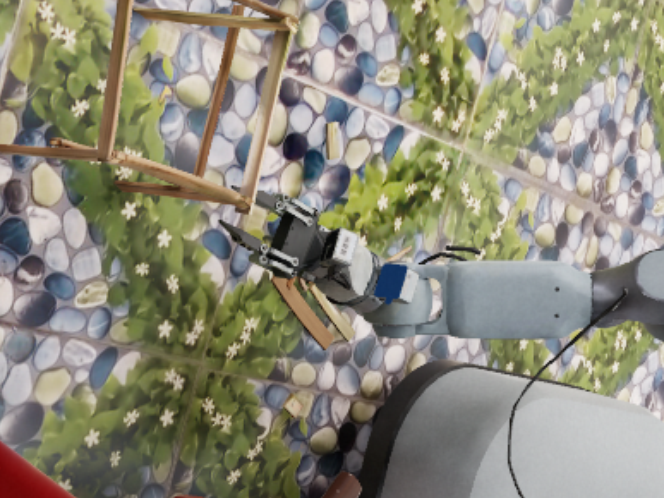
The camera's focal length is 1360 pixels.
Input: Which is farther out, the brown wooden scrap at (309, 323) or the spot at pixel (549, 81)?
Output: the spot at pixel (549, 81)
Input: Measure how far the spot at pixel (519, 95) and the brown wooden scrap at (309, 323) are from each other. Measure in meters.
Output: 0.56 m
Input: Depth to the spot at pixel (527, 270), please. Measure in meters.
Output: 1.71 m
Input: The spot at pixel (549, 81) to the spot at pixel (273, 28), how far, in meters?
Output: 0.84 m
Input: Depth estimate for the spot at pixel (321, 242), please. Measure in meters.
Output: 1.64 m
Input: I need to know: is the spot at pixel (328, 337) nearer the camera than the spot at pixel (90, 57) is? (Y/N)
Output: N
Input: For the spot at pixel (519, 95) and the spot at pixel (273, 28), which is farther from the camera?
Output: the spot at pixel (519, 95)
